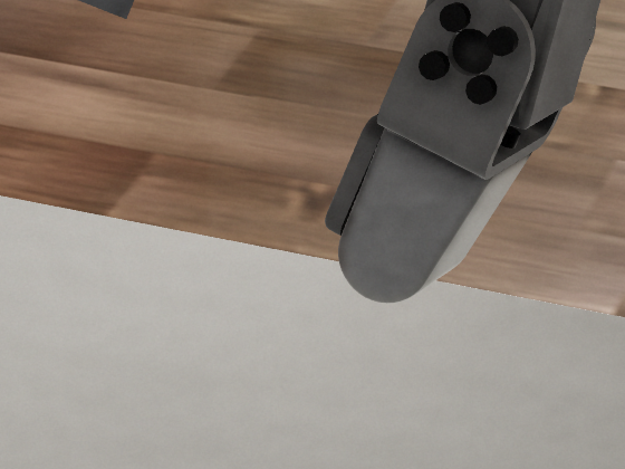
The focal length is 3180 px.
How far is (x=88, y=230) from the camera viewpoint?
0.78 m

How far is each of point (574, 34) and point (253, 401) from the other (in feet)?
0.95

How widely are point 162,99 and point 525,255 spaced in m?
0.33

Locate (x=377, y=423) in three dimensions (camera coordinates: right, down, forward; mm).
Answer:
(15, 42, 708)

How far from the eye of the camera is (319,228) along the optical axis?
221.0 centimetres

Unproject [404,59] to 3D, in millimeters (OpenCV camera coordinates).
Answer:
(12, -23, 428)

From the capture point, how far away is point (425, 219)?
43.7cm

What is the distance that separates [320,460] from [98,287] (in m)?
0.09

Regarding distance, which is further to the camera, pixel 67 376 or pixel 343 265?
pixel 67 376

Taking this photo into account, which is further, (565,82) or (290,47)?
(290,47)

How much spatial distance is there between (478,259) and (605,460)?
1.48 m

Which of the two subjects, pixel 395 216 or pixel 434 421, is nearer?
pixel 395 216

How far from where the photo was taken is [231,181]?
2.26 meters

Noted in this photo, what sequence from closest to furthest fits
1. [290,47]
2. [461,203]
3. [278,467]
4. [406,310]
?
[461,203] < [278,467] < [406,310] < [290,47]

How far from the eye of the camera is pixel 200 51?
2.42 m

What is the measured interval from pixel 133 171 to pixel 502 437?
1.58 m

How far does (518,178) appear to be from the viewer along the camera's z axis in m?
2.27

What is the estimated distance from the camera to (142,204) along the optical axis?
2.24 meters

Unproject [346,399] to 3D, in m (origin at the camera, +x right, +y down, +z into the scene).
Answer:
(0.008, 0.037, 0.716)

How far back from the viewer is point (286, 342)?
2.412ft

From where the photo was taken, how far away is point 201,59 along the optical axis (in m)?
2.41

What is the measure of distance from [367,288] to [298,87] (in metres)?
1.94

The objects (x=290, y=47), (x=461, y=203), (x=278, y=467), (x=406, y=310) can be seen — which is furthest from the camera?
(x=290, y=47)
